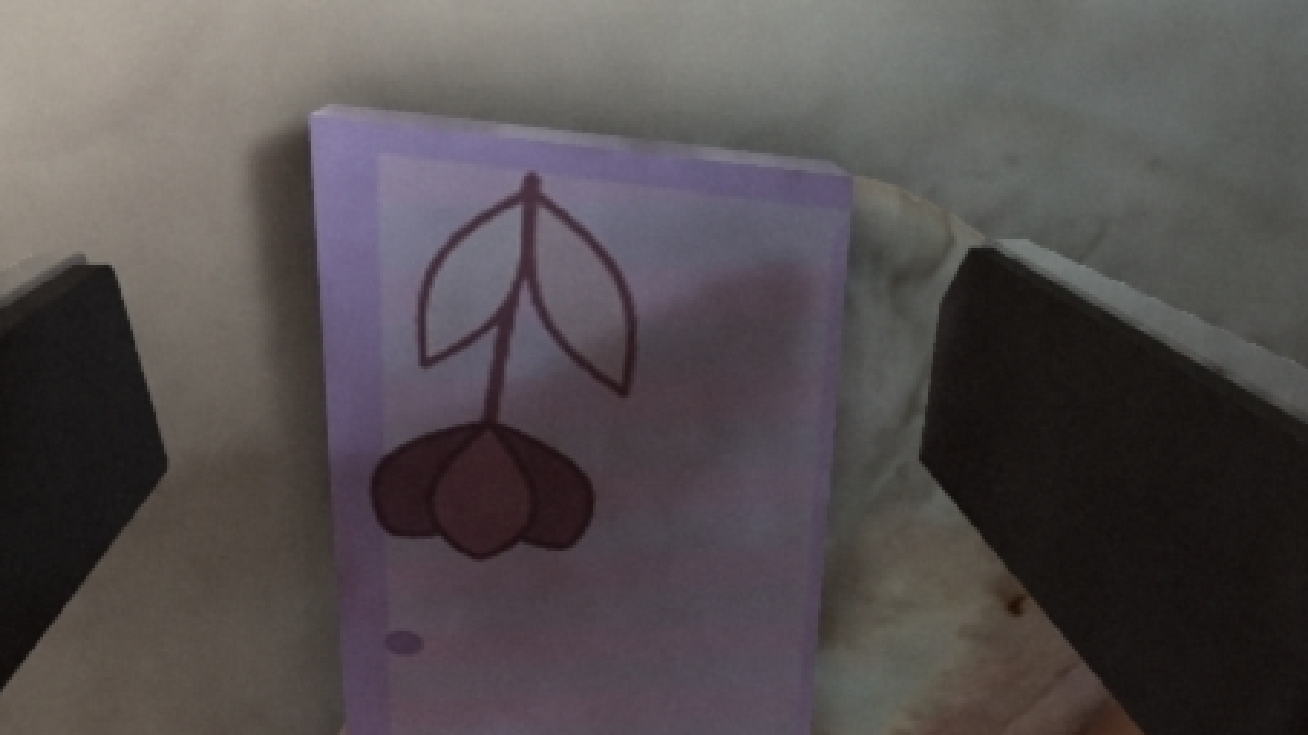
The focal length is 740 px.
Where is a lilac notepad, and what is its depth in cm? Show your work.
Position in the image: (545, 557)
Endpoints: (334, 514), (826, 514)
Size in the image = 826 − 334 = 492 px
Actual size ≈ 7.1 cm
Depth = focal length × actual size / size in the image = 740 × 7.1 / 492 = 10.7 cm
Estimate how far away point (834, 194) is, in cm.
8.7
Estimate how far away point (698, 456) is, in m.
0.103
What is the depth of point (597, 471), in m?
0.103
